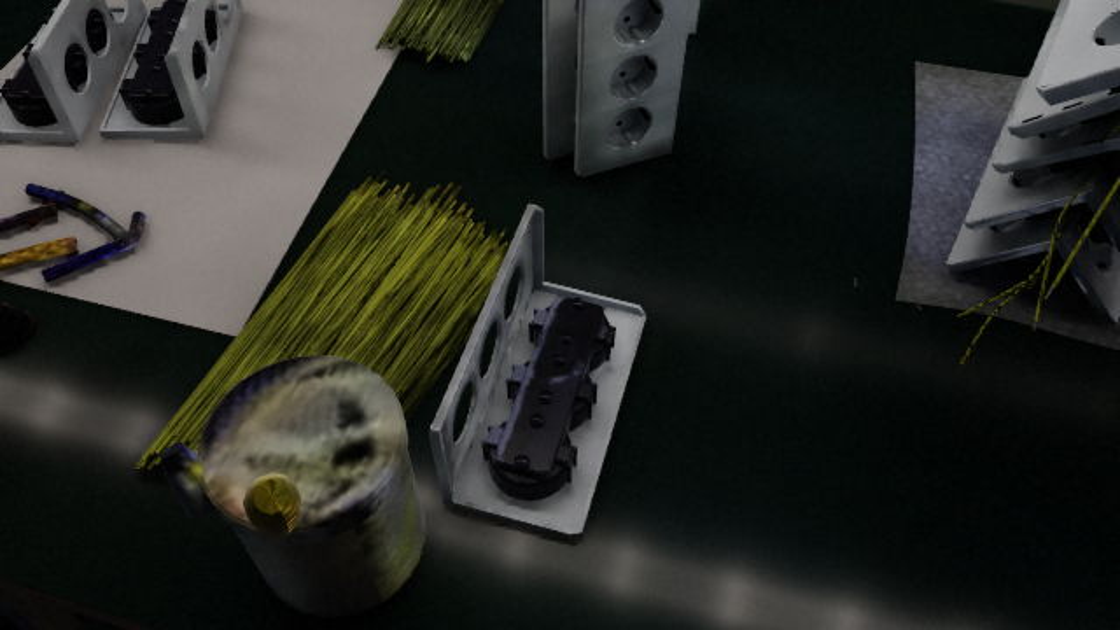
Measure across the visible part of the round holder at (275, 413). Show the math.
Real size ≈ 14.8 cm
Edges: (231, 388), (407, 578)
Size in the image = sqrt((407 - 231)^2 + (578 - 388)^2) = 259 px
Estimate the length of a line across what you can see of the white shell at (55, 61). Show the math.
Real size ≈ 7.7 cm
Edges: (28, 47), (106, 88)
Size in the image = sqrt((106 - 28)^2 + (88 - 47)^2) = 88 px
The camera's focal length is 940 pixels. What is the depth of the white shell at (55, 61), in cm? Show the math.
Depth = focal length * real size / size in the image = 940 * 7.7 / 88 = 82.2 cm
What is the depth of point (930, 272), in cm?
69.1
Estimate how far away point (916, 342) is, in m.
0.654
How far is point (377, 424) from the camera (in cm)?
47.1
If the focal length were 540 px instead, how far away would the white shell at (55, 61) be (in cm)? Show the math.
Depth = focal length * real size / size in the image = 540 * 7.7 / 88 = 47.2 cm
